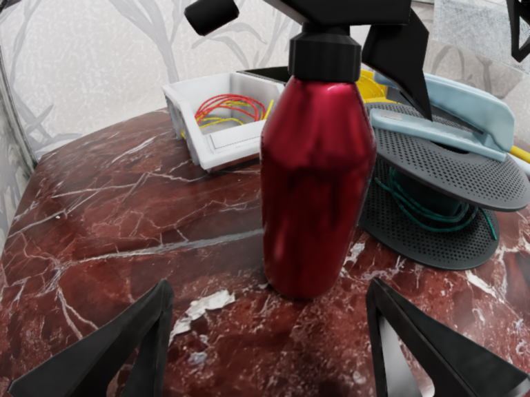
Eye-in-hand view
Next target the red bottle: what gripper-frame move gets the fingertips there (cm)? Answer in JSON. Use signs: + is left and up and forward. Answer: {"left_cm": -2.1, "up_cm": 6.0, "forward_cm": 1.0}
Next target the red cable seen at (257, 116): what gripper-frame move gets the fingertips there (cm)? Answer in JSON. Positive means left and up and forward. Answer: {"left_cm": 1.0, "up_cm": 3.9, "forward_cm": 22.0}
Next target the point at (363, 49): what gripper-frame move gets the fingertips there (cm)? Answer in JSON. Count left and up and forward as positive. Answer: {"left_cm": -3.8, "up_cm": 10.0, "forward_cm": 3.1}
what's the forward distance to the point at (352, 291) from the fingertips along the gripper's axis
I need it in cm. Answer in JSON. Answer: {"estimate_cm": 3.1}
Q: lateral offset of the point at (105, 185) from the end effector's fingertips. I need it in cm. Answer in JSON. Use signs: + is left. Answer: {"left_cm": 19.3}
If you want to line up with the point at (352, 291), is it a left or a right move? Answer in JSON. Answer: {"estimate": "right"}
